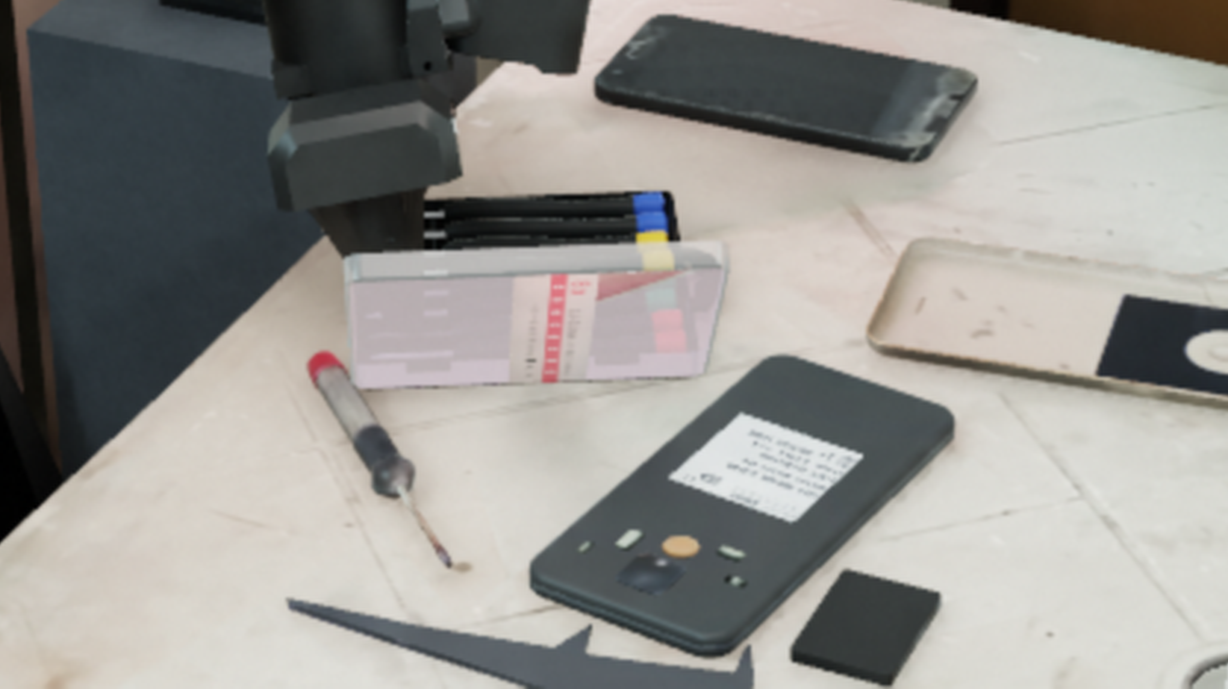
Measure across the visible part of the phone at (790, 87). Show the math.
Physical size ~ 14.2 cm
Edge pixels: (616, 55), (956, 119)
Size in the image = sqrt((956 - 616)**2 + (119 - 55)**2) = 346 px
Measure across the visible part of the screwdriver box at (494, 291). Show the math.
Physical size ~ 12.3 cm
Edge pixels: (345, 297), (726, 283)
Size in the image = sqrt((726 - 345)**2 + (297 - 283)**2) = 381 px
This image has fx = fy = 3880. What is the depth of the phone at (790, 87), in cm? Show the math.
Depth = focal length * physical size / size in the image = 3880 * 14.2 / 346 = 159.2 cm
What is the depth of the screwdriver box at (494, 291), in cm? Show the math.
Depth = focal length * physical size / size in the image = 3880 * 12.3 / 381 = 125.3 cm
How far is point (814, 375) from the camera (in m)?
1.34
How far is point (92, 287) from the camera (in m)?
1.66
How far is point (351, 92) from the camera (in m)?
1.29
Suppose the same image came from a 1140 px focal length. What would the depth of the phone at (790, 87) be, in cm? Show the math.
Depth = focal length * physical size / size in the image = 1140 * 14.2 / 346 = 46.8 cm
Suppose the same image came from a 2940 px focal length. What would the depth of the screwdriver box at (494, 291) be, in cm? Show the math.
Depth = focal length * physical size / size in the image = 2940 * 12.3 / 381 = 94.9 cm
